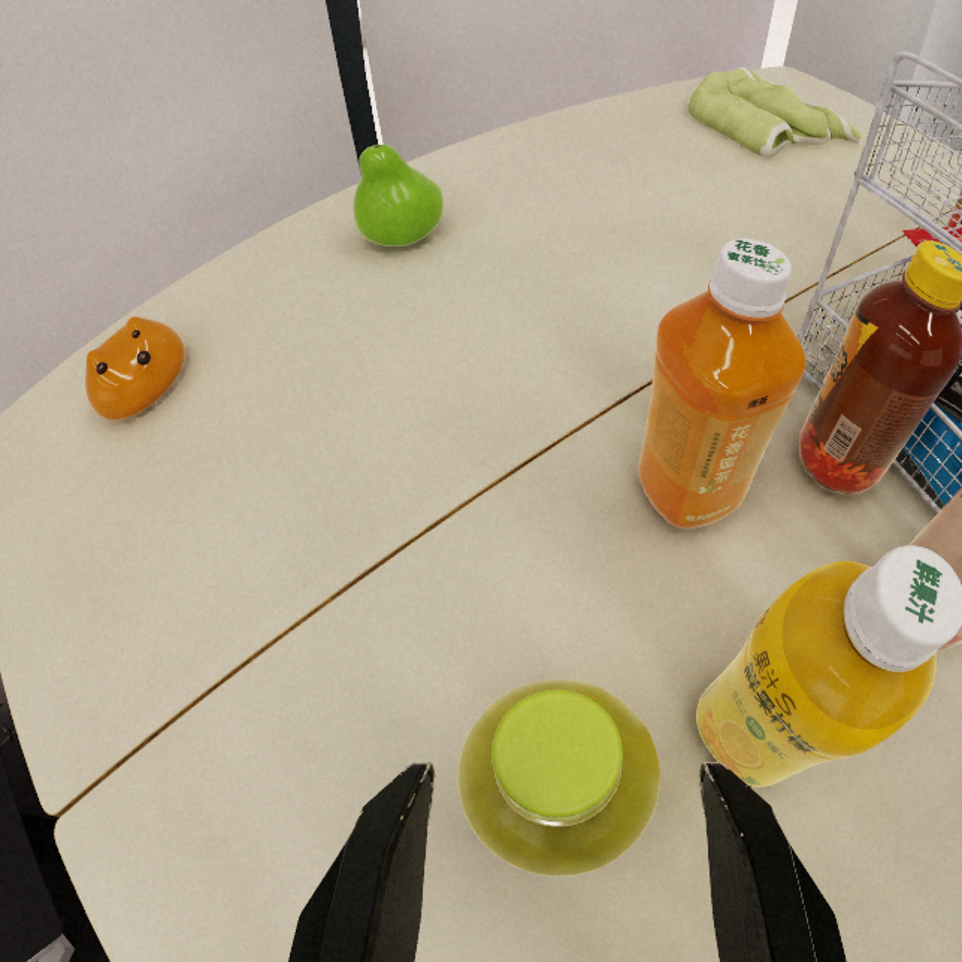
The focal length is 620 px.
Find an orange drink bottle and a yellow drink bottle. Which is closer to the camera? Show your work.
Orange drink bottle: at (705, 348), depth ~ 22.9 cm
Yellow drink bottle: at (793, 710), depth ~ 17.7 cm
Comparison: 17.7 < 22.9
Closer to the camera: yellow drink bottle
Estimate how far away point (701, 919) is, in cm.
25.4
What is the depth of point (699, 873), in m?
0.264
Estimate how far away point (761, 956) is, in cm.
7.9
